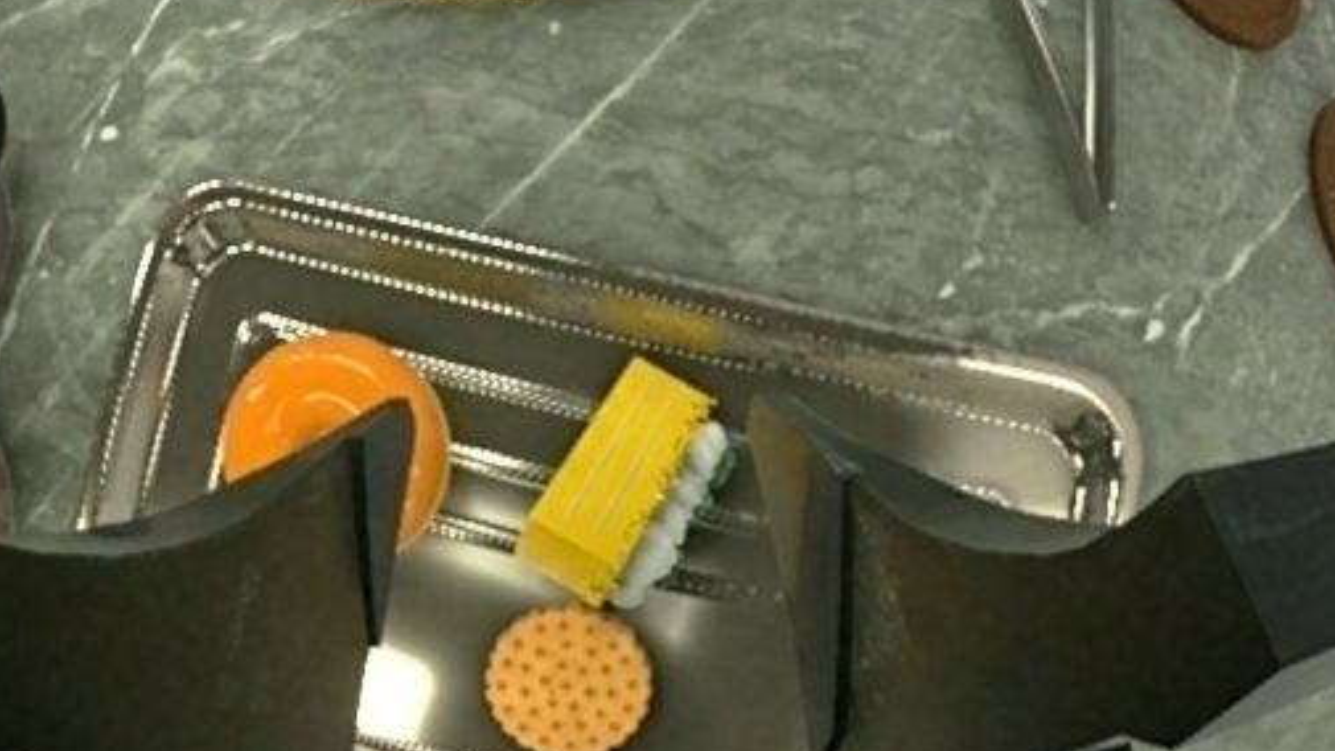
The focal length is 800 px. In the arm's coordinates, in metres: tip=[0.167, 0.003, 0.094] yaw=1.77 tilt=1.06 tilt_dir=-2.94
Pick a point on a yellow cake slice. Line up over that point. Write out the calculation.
Yellow cake slice: pixel (622, 503)
Going straight down, the gripper lands at: (596, 415)
Gap right in the image: about 0.006 m
Gap up in the image: about -0.024 m
Image right, in the arm's axes = (cos(yaw), sin(yaw)) = (cos(1.77), sin(1.77)) = (-0.198, 0.980)
Image up, in the arm's axes = (-sin(yaw), cos(yaw)) = (-0.980, -0.198)
Move = gap right * image right + gap up * image up = 0.006 * (-0.198, 0.980) + (-0.024) * (-0.980, -0.198) = (0.022, 0.011) m
Goal = tip + move = (0.167, 0.003) + (0.022, 0.011) = (0.189, 0.014) m
Distance to move = sqrt(0.022^2 + 0.011^2) = 0.025 m
Lined up to begin with (within 0.02 m)? 0.025 >= 0.02, so no
